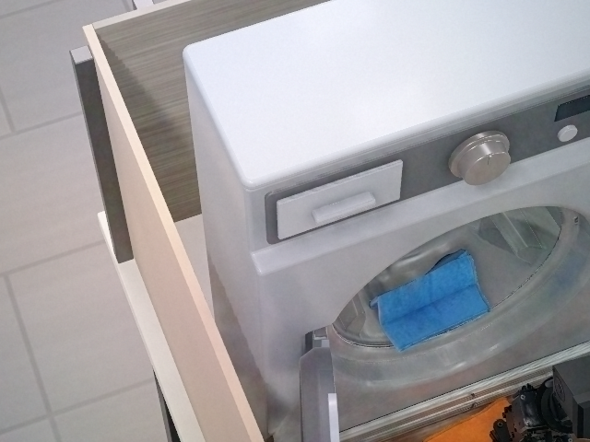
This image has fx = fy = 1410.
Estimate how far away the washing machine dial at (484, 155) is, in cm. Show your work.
Actual size ~ 4.8 cm
Endpoints: (454, 174), (508, 142)
Size in the image = sqrt((508 - 454)**2 + (174 - 142)**2) = 63 px
Distance = focal length * actual size / size in the image = 1410 * 4.8 / 63 = 107.4 cm
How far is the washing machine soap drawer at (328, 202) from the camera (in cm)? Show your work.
Actual size ~ 10.0 cm
Endpoints: (277, 220), (400, 178)
Size in the image = sqrt((400 - 277)**2 + (220 - 178)**2) = 130 px
Distance = focal length * actual size / size in the image = 1410 * 10.0 / 130 = 108.5 cm
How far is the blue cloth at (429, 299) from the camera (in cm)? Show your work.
Actual size ~ 10.6 cm
Endpoints: (379, 322), (477, 279)
Size in the image = sqrt((477 - 379)**2 + (322 - 279)**2) = 107 px
Distance = focal length * actual size / size in the image = 1410 * 10.6 / 107 = 139.7 cm
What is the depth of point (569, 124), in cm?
110.0
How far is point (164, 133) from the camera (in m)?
1.53
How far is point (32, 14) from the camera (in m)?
2.92
